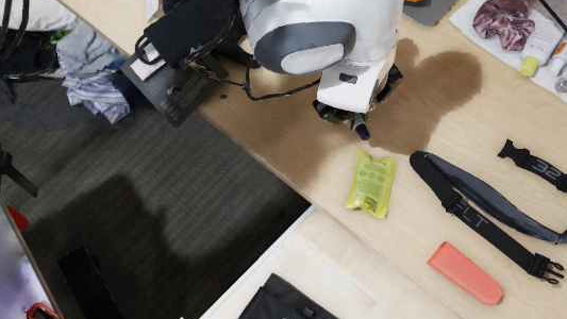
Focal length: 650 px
**In terms of distance to the camera, which is greater: the yellow green translucent packet seen at 378,178 or the point at 286,51?**
yellow green translucent packet seen at 378,178

**the depth at the black pouch seen at 277,318 (centimetres)? A rough figure will do. Number only.**
96

**the depth at the black strap seen at 443,172 (centimetres)? A rough figure will do. Number only.**
95

**When you look at this photo, can you tell me which of the two, the red case seen at 444,257 or the point at 179,18, is positioned farther away from the camera that took it?**
point at 179,18

